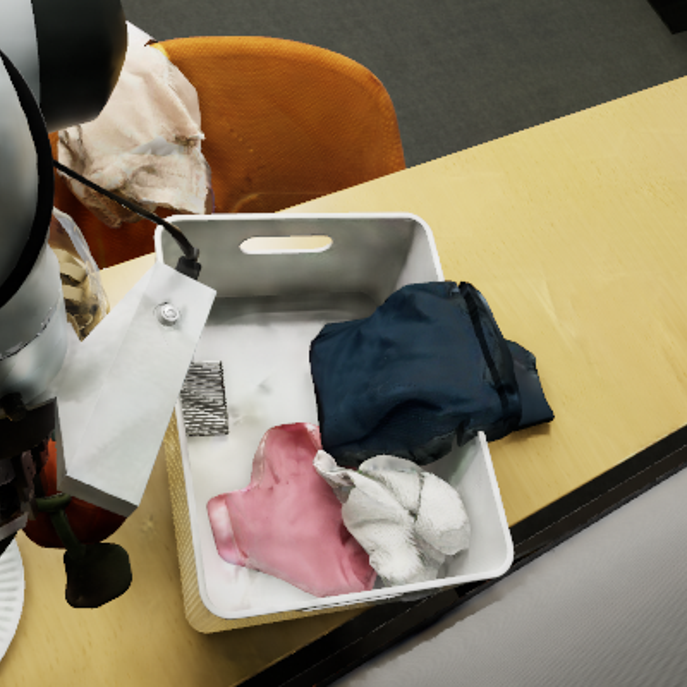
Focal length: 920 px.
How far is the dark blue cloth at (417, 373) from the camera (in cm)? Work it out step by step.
Real size ≈ 21.3 cm
Opposite edges: (316, 409), (511, 341)
Size in pixels = √((511 - 316)² + (409 - 341)²) = 207 px
Depth = focal length · real size / size in pixels = 920 · 21.3 / 207 = 94.7 cm
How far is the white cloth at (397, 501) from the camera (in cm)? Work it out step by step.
Real size ≈ 10.1 cm
Opposite edges: (350, 533), (436, 477)
Size in pixels = √((436 - 350)² + (533 - 477)²) = 103 px
Depth = focal length · real size / size in pixels = 920 · 10.1 / 103 = 90.2 cm
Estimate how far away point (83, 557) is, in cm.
63.7
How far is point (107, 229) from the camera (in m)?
1.253
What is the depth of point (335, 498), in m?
0.939
